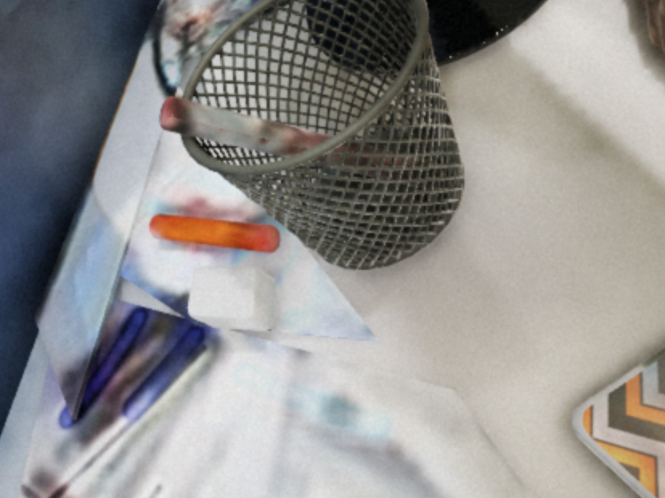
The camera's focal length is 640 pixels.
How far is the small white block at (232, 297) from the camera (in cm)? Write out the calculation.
Actual span ~ 3.9 cm
Opposite edges: (189, 295), (274, 299)
Span in the image = sqrt((274 - 189)**2 + (299 - 295)**2) = 85 px
Depth = focal length * actual span / span in the image = 640 * 3.9 / 85 = 29.4 cm
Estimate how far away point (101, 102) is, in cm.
43.7
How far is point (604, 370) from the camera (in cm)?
22.6
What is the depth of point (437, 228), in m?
0.279
